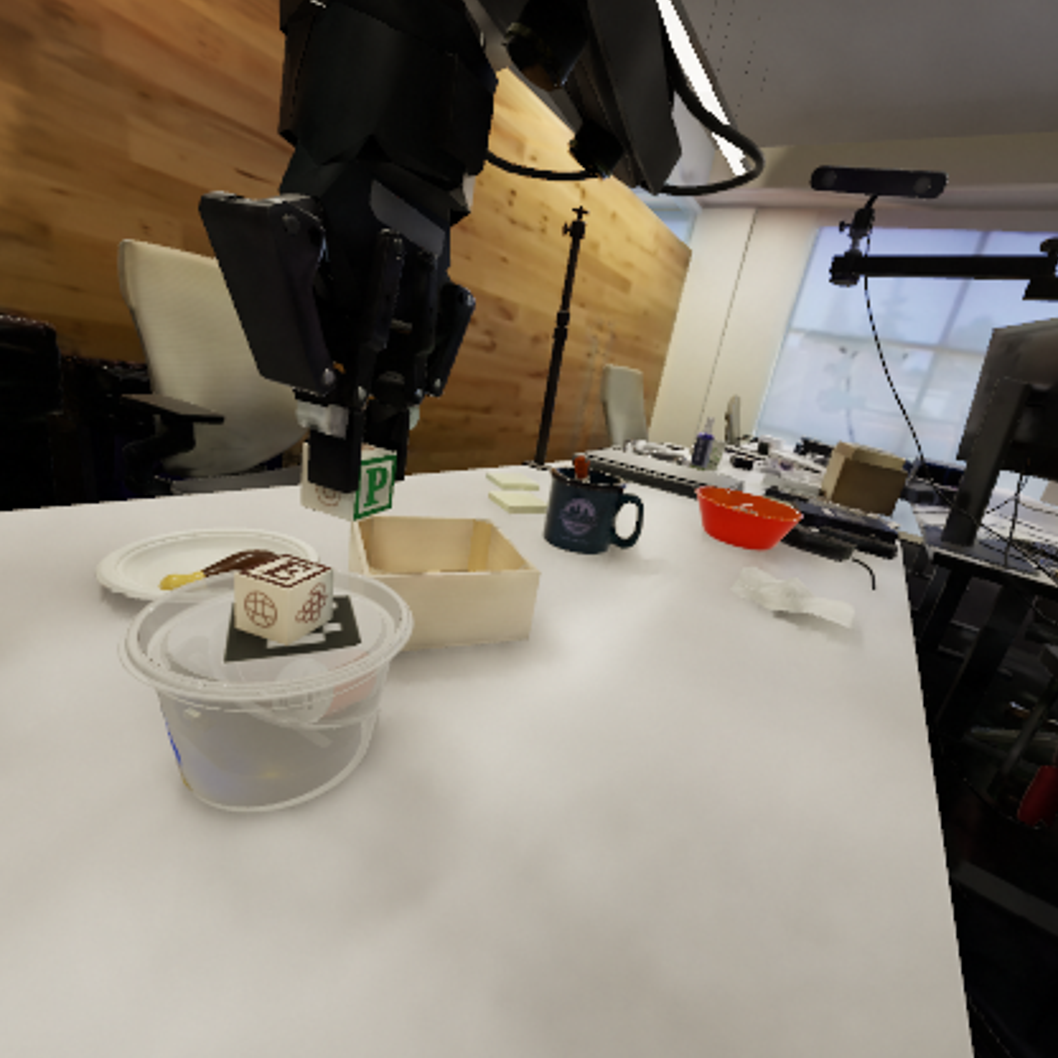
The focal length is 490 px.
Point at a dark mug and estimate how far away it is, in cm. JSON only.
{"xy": [578, 517], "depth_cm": 61.1}
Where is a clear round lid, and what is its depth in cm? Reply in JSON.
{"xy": [171, 647], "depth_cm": 21.2}
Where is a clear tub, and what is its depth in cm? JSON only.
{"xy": [217, 759], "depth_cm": 20.8}
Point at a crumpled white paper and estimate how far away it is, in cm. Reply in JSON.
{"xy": [774, 593], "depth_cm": 58.2}
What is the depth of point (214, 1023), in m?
0.158
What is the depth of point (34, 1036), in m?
0.148
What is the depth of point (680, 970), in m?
0.197
